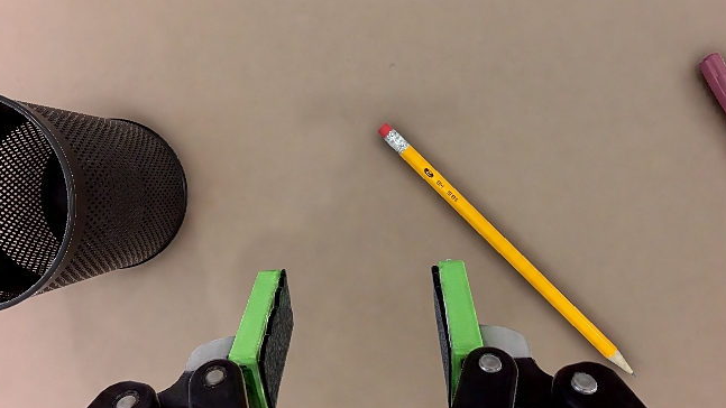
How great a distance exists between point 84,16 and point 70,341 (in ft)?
0.598

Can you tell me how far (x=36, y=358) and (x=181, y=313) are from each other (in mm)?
90

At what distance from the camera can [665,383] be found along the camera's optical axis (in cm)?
26.4

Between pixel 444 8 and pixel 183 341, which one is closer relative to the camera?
pixel 444 8

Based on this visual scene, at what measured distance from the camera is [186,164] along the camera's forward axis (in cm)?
27.7

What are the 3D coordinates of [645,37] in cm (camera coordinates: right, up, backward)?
(14.4, 8.5, -25.6)

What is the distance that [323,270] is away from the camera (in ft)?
0.900

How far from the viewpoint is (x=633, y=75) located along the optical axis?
257 millimetres

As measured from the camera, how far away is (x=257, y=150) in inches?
10.77

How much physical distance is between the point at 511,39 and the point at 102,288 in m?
0.261

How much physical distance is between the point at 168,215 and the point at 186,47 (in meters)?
0.092

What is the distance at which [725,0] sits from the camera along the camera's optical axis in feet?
0.827

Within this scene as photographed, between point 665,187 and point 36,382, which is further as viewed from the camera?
point 36,382

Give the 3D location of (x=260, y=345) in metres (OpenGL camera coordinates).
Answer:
(-0.026, -0.036, -0.129)

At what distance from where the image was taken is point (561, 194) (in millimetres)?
263

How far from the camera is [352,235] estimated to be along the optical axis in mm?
272
